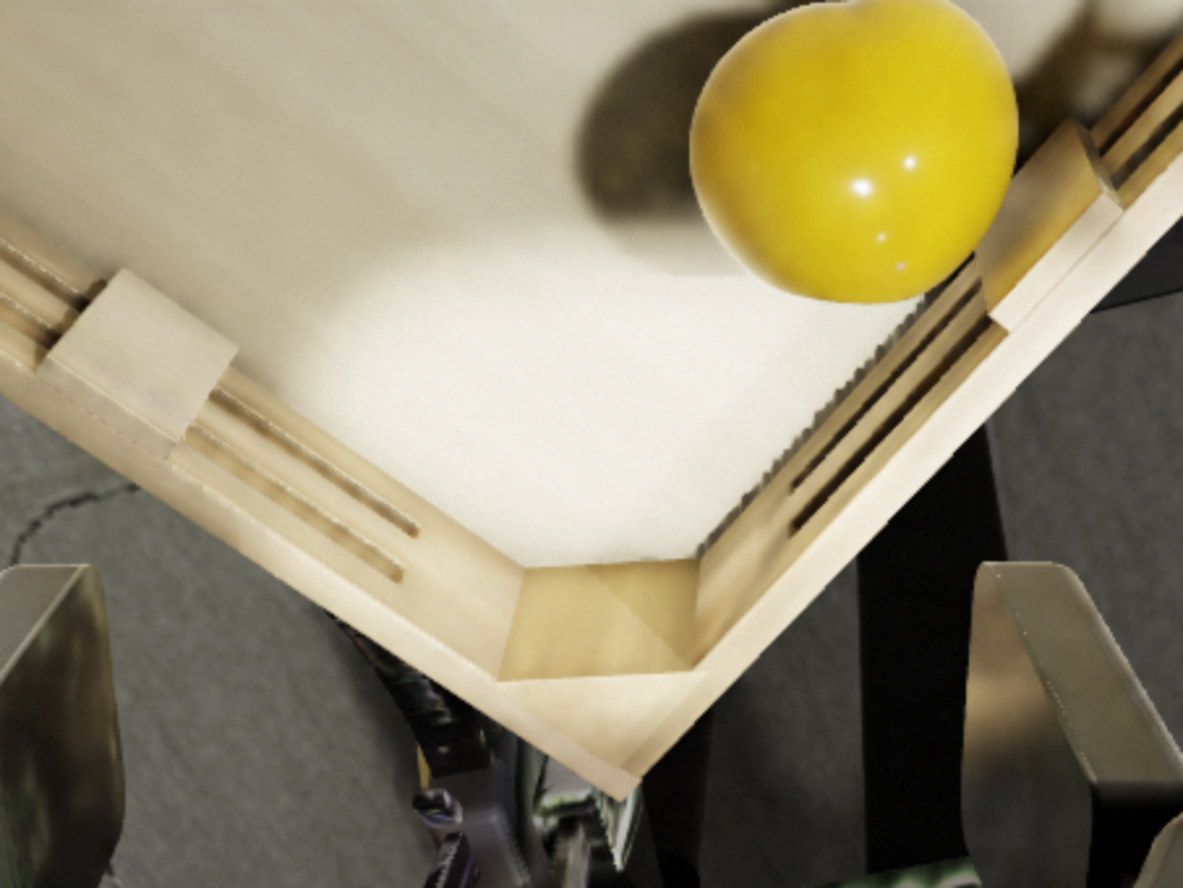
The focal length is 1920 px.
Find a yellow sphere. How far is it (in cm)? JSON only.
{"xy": [917, 147], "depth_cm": 34.6}
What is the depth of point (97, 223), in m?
0.420
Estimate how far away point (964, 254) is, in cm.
36.6
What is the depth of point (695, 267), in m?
0.414
